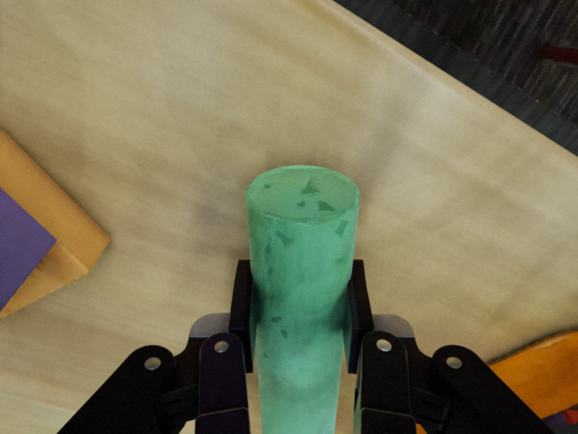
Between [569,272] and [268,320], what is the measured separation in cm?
15.4

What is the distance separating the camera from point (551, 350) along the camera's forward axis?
212 millimetres

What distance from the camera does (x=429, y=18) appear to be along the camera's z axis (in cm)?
103.2

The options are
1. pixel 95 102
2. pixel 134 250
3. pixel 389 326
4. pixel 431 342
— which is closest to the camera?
pixel 389 326

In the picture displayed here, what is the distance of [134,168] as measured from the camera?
0.524 feet

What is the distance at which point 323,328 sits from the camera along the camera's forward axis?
140 millimetres

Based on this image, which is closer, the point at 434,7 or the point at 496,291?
the point at 496,291

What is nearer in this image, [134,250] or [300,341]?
[300,341]

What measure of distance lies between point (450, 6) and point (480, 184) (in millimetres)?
1051

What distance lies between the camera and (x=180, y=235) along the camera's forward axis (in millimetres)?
177

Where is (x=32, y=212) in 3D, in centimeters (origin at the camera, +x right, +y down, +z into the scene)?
(-9.4, -0.2, 14.6)

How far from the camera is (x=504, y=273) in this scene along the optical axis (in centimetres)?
19.4

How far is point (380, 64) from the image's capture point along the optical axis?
141mm

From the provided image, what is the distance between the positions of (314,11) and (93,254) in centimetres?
12.5

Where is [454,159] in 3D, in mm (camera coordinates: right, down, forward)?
(67, -23, 161)

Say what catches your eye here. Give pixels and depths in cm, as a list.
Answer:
- green block [291,310]: 13.3 cm

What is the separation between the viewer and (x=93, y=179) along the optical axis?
16.2 cm

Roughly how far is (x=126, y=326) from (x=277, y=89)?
144 mm
